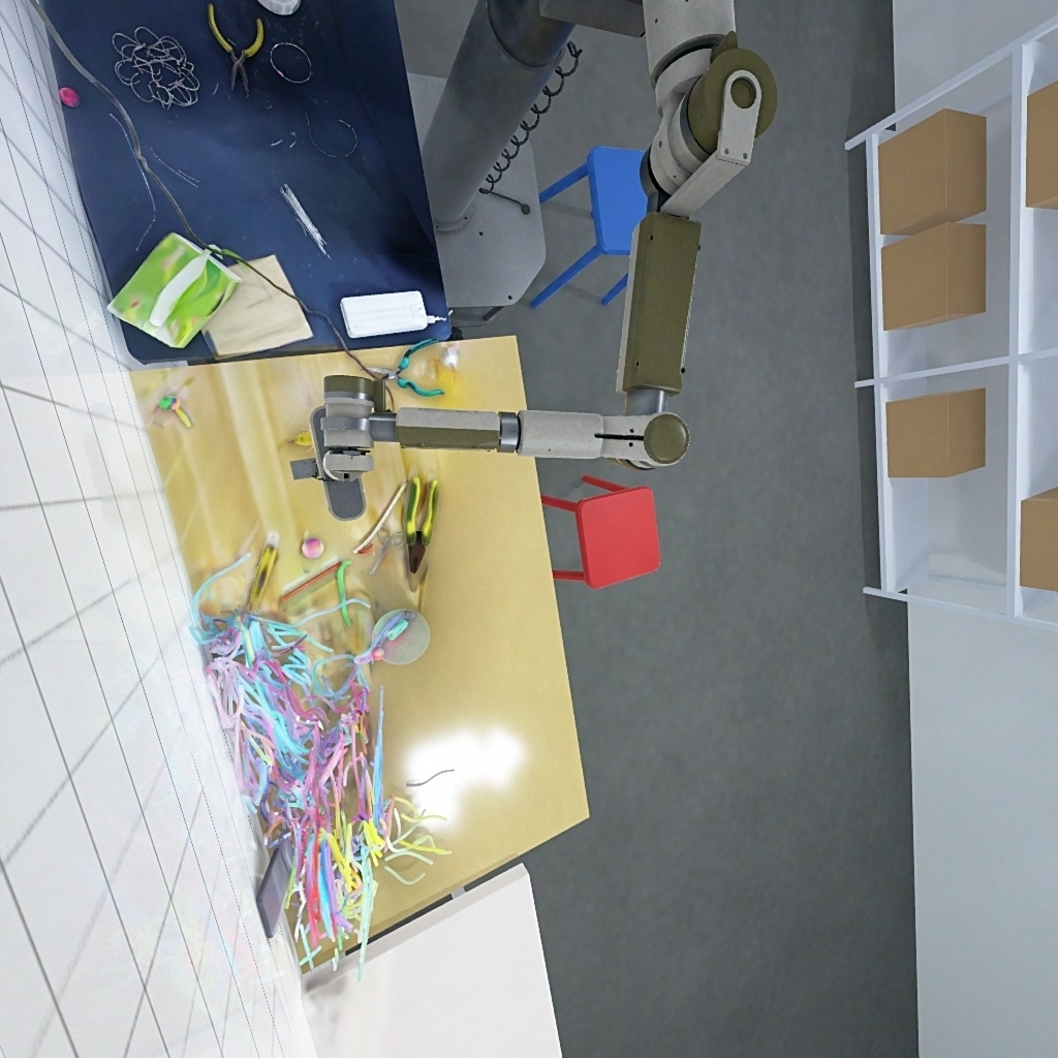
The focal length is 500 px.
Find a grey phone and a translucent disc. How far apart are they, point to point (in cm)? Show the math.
Grey phone: at (272, 882), depth ≈ 87.4 cm
Translucent disc: at (411, 640), depth ≈ 95.5 cm
Offset across the image ≈ 46.3 cm
Depth offset = 95.5 − 87.4 = 8.1 cm
Total distance = √(offset across the image² + depth offset²) = √(46.3² + 8.1²) = 47.0 cm
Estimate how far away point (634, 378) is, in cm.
64.0
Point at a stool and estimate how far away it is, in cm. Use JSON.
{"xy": [608, 200], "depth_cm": 147.2}
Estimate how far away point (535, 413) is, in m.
0.57
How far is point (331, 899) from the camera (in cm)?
97.8
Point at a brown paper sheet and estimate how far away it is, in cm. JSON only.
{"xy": [248, 330], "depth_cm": 87.9}
